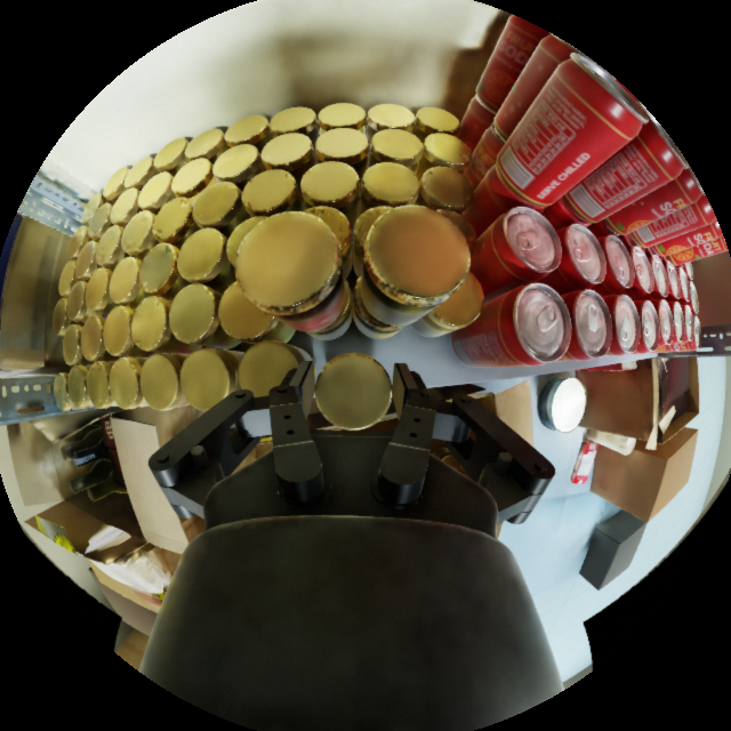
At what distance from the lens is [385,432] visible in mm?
92

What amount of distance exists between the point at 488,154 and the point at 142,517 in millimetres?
671

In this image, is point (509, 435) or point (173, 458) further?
point (509, 435)

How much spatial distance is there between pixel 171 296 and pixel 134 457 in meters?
0.272

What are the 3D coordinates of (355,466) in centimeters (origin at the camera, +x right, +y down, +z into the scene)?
(-0.3, 3.0, 7.4)

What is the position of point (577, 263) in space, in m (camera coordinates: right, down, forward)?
(0.167, -0.081, 0.149)

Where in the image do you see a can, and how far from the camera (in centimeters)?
[540,159], 9.9 centimeters

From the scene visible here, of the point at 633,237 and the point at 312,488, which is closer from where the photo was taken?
the point at 312,488

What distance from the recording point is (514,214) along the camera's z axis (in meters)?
0.150

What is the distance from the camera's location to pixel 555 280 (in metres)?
0.174

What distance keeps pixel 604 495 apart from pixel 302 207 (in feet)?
3.804

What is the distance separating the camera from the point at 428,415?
0.090 meters

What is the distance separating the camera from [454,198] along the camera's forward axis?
186 mm

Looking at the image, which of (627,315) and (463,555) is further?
(627,315)

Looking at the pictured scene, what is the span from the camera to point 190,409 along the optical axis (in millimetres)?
520

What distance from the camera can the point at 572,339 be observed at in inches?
5.95

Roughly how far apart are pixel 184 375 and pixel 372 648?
0.717ft

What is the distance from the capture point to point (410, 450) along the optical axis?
0.226 feet
